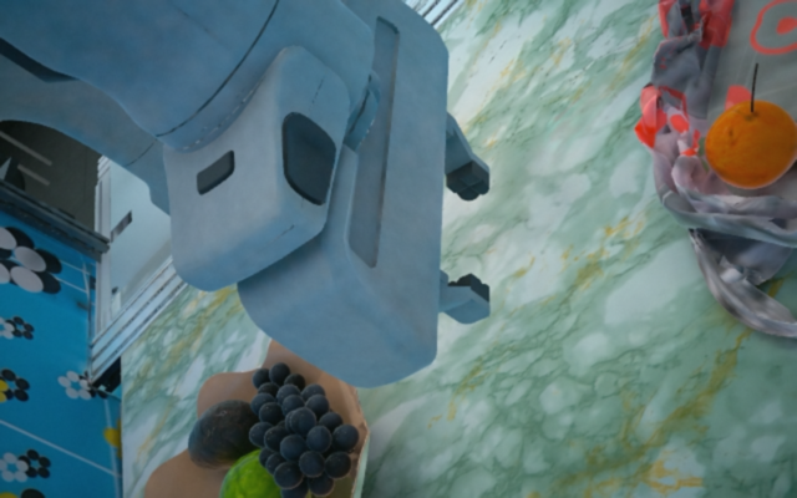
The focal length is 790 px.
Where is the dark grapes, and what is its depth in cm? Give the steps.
Location: (319, 436)
Edge pixels: (259, 459), (329, 402)
Apparent size = sqrt((329 - 259)**2 + (459 - 402)**2) = 90 px
Physical size ~ 6.5 cm
Depth = focal length * physical size / apparent size = 790 * 6.5 / 90 = 57.1 cm
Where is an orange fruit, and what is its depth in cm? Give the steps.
Location: (740, 150)
Edge pixels: (725, 181), (779, 107)
Apparent size = sqrt((779 - 725)**2 + (181 - 107)**2) = 92 px
Physical size ~ 5.2 cm
Depth = focal length * physical size / apparent size = 790 * 5.2 / 92 = 44.7 cm
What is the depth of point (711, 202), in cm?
45.9
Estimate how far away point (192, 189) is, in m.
0.291
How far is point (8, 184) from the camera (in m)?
1.130
